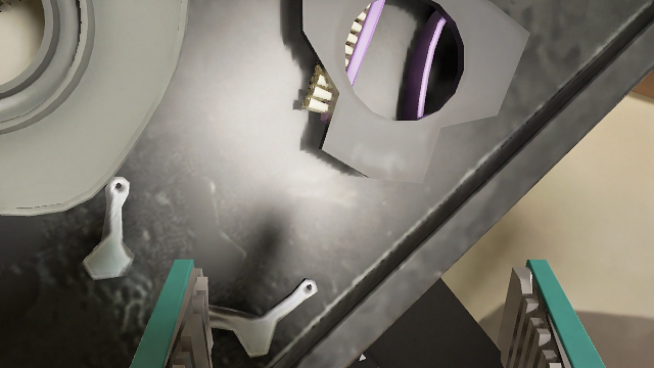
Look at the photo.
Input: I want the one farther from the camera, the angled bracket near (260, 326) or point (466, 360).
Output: Point (466, 360)
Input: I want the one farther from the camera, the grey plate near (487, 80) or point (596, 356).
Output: The grey plate near (487, 80)
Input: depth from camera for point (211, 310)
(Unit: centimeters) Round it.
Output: About 27 centimeters
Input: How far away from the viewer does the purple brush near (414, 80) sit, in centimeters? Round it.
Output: About 28 centimeters
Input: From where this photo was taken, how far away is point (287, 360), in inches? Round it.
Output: About 11 inches
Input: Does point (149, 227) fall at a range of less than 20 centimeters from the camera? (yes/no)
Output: No
